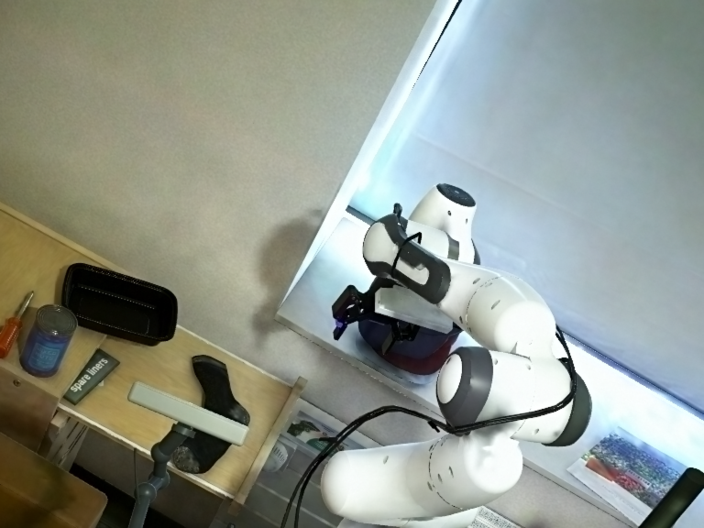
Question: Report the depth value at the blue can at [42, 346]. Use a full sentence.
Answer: From where the picture was taken, the blue can at [42, 346] is about 2.92 metres away.

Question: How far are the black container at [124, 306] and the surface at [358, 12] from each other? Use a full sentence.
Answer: The surface at [358, 12] lies at a distance from the black container at [124, 306] of about 0.74 metres.

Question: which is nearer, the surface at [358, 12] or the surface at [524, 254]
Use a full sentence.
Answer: Of the surface at [358, 12] and the surface at [524, 254], nearest the camera position is the surface at [358, 12].

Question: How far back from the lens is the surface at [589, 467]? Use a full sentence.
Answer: The depth of the surface at [589, 467] is 3.31 metres.

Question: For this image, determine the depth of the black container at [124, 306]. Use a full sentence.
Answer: Measured from the camera, the black container at [124, 306] is 3.19 metres away.

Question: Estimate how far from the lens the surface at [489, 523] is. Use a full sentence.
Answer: From the lens, the surface at [489, 523] is about 3.33 metres away.

